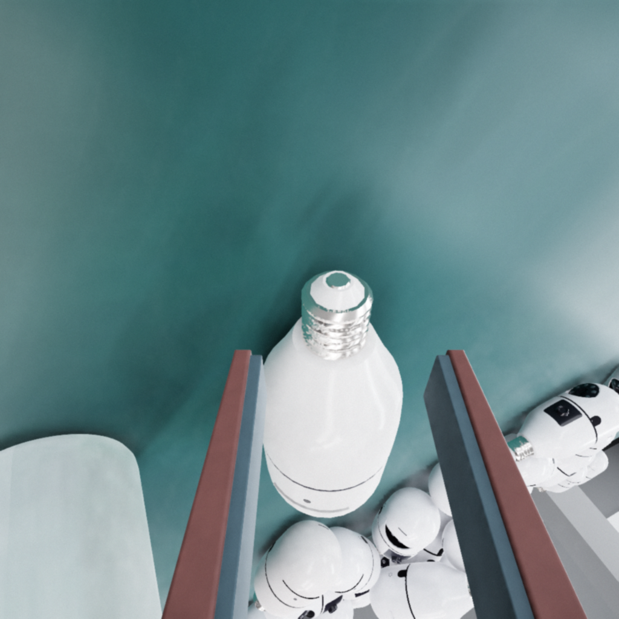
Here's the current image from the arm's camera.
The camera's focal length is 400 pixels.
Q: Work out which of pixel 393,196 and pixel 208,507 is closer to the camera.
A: Pixel 208,507.
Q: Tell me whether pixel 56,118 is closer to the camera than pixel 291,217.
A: Yes.
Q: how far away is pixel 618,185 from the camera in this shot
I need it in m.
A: Approx. 0.224 meters.
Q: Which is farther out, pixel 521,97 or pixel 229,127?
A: Pixel 521,97.
